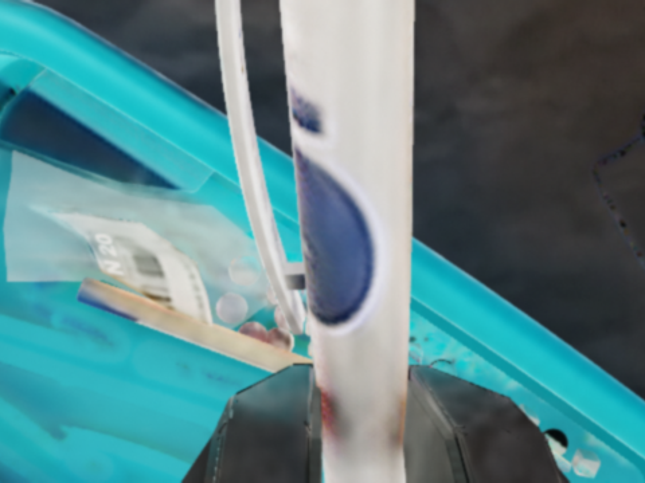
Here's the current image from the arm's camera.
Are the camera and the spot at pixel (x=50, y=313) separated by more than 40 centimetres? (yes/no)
no
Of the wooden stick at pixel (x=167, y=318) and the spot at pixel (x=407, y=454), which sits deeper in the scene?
the wooden stick at pixel (x=167, y=318)
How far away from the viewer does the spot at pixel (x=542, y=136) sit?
19.1 centimetres
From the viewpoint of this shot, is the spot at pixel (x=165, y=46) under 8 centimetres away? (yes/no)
no
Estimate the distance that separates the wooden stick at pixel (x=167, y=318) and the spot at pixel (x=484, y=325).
8.3 centimetres
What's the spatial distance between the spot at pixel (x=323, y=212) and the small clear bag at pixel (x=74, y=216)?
9.8 centimetres
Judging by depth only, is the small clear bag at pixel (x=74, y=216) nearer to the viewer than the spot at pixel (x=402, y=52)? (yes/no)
no
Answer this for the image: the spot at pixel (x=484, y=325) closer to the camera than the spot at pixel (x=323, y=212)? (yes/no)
no
